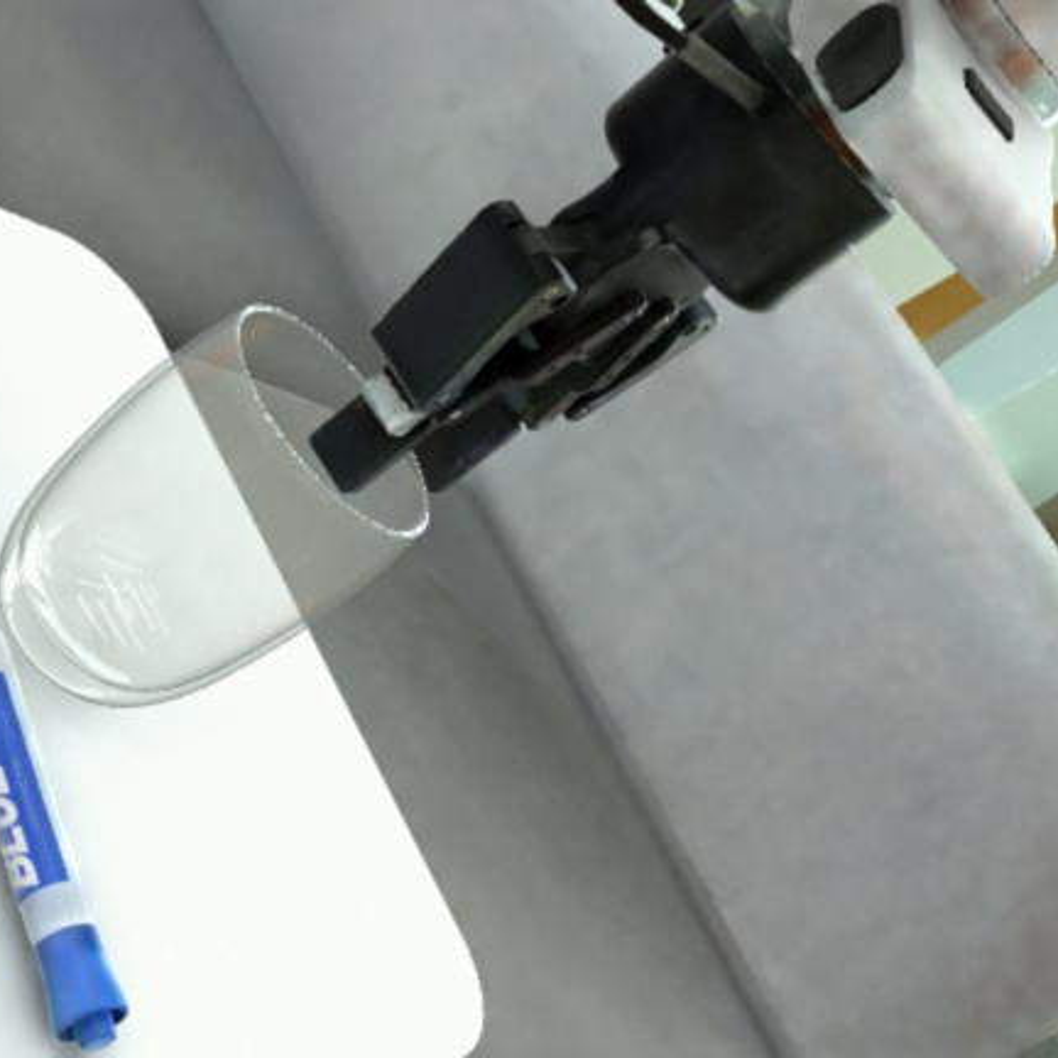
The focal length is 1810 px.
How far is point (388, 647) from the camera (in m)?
1.19
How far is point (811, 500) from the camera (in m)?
1.44
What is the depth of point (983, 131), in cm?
43.3
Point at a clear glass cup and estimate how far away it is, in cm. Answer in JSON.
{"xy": [197, 471], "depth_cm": 48.7}
